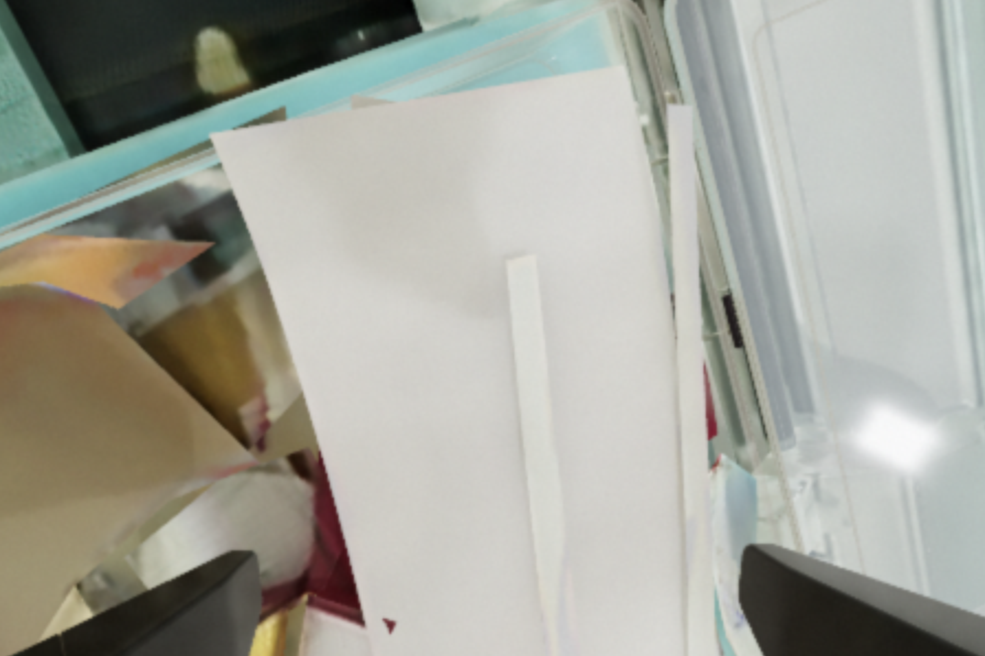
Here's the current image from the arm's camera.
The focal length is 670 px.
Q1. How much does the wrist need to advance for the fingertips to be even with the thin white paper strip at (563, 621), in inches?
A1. It's 2.2 in.

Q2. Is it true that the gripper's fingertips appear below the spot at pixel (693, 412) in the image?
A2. Yes.

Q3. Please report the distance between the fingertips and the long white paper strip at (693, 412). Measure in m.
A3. The long white paper strip at (693, 412) is 0.104 m away.

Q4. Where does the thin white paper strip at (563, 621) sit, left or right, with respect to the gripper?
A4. Right, I think.

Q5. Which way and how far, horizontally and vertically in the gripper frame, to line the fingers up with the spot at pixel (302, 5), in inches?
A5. The sideways and vertical offset from the gripper's axis to the spot at pixel (302, 5) is 2.1 in left and 4.8 in up.

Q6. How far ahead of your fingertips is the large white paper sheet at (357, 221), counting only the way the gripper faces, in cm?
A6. About 4.2 cm.

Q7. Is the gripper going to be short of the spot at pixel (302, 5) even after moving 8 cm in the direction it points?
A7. yes

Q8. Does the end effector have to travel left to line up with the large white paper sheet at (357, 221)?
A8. yes

